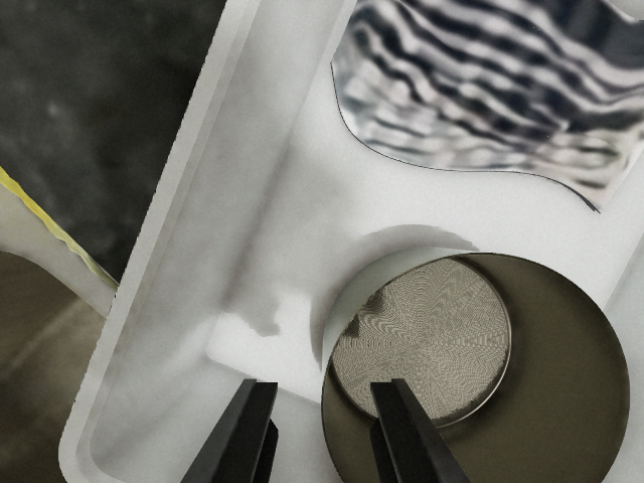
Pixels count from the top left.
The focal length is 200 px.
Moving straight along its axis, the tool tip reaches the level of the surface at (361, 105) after 4 centimetres.
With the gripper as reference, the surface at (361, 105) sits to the right.
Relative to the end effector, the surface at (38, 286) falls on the left.
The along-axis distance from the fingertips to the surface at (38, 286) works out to 15 centimetres.
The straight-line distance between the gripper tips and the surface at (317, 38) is 16 centimetres.
